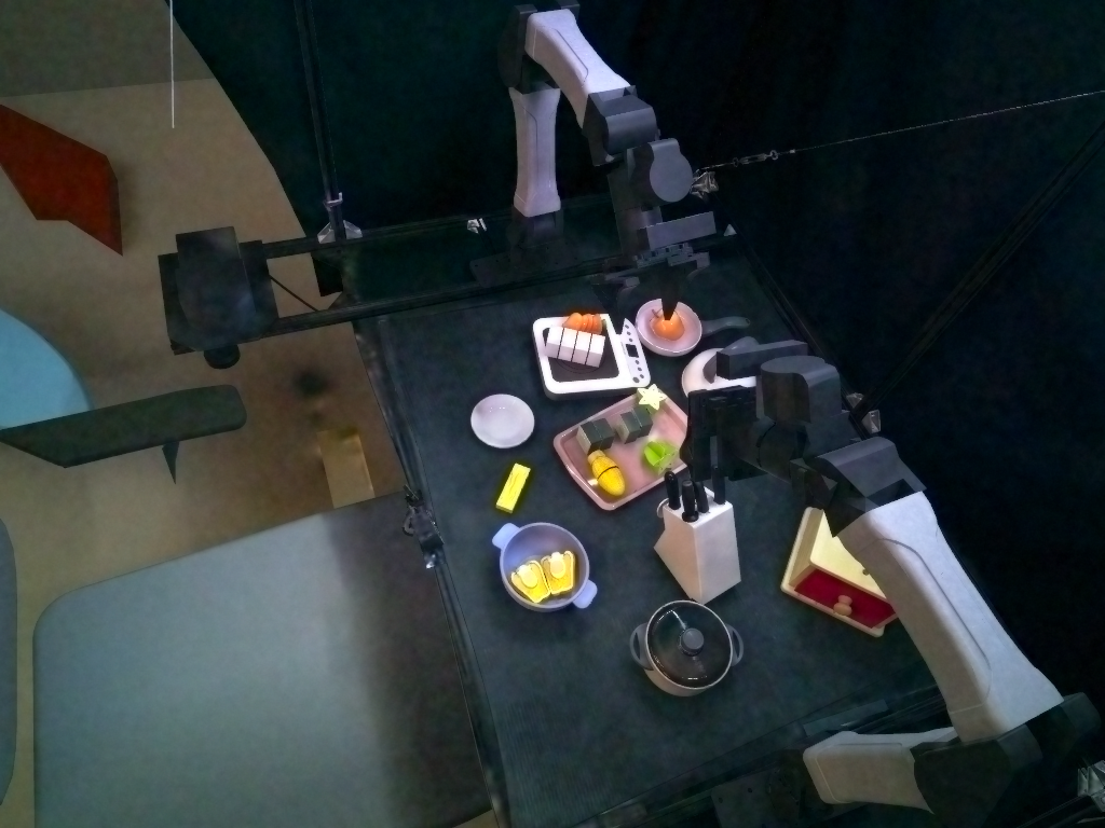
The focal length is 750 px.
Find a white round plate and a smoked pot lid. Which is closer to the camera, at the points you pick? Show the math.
White round plate: pixel (513, 413), depth ~ 118.7 cm
Smoked pot lid: pixel (681, 658), depth ~ 94.5 cm
Compare the depths: 94.5 < 118.7
Closer to the camera: smoked pot lid
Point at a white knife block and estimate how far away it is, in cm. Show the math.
Pixel: (706, 571)
Edge pixels: (658, 553), (736, 544)
Span in pixels = sqrt((736 - 658)**2 + (553 - 544)**2) = 79 px
Physical span ~ 11.5 cm
Depth = focal length * physical span / span in pixels = 750 * 11.5 / 79 = 109.2 cm
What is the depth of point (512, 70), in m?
1.05
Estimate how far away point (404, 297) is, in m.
1.27
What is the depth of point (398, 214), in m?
1.35
